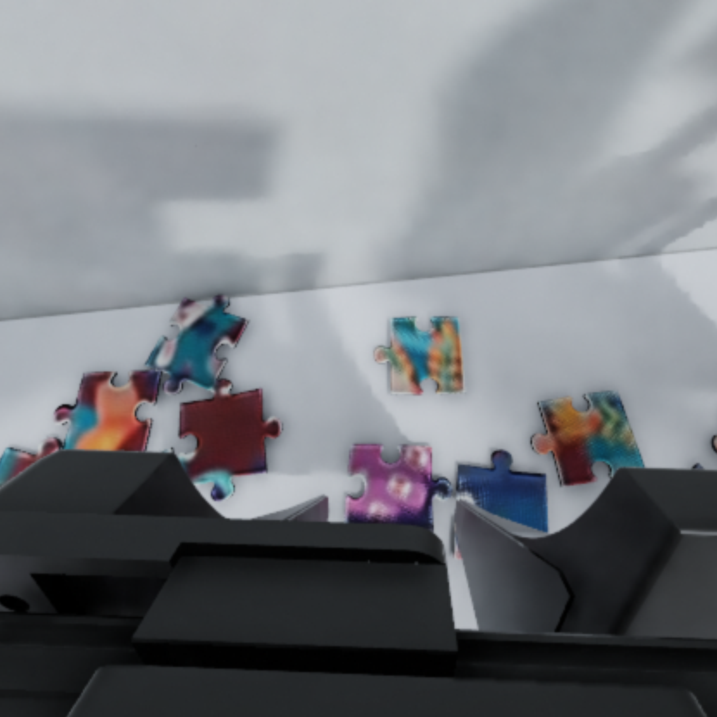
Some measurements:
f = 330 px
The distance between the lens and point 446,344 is 19.0 cm.
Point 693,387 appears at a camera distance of 17.0 cm.
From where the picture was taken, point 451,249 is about 18.1 cm away.
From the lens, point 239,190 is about 13.6 cm away.
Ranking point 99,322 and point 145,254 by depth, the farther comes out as point 99,322.
